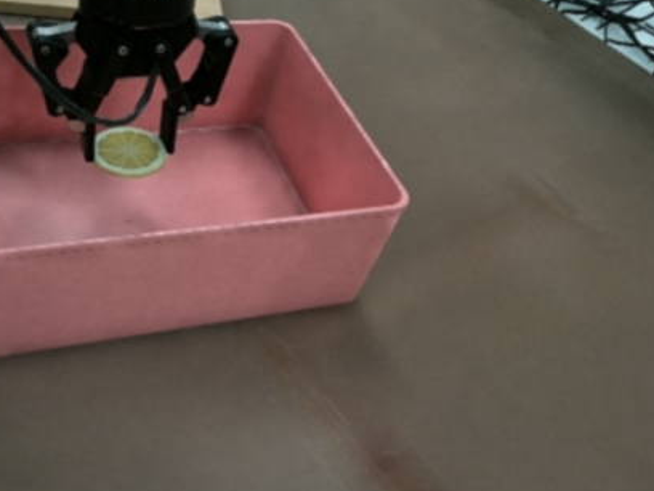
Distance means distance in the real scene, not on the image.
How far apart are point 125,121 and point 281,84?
0.264 meters

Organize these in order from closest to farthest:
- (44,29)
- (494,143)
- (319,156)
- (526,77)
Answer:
1. (44,29)
2. (319,156)
3. (494,143)
4. (526,77)

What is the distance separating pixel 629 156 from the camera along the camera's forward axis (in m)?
0.887

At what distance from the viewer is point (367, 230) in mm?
581

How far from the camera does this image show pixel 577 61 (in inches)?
40.03

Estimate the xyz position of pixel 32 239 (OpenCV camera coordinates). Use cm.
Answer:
(-21.5, -0.4, 61.7)

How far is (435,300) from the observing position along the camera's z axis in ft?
2.198

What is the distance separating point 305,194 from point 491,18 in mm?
465

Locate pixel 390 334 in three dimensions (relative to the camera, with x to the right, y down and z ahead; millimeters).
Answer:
(46, 65, 633)

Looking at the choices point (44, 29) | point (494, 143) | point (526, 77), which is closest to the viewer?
point (44, 29)

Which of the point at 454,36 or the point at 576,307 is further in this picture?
the point at 454,36

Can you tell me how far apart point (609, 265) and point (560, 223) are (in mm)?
57

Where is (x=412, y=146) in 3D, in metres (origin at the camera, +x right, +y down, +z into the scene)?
(0.080, -0.092, 0.818)

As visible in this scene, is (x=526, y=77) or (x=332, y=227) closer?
(x=332, y=227)

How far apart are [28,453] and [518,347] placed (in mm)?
358

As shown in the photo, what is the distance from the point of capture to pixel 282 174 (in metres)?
0.739

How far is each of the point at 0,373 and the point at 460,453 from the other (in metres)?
0.301

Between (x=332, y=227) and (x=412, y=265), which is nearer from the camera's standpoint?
(x=332, y=227)

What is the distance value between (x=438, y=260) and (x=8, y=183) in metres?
0.346

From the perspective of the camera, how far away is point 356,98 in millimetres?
859

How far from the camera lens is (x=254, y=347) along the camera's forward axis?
595 millimetres

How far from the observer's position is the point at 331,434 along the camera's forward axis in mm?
556

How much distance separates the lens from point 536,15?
1086 millimetres
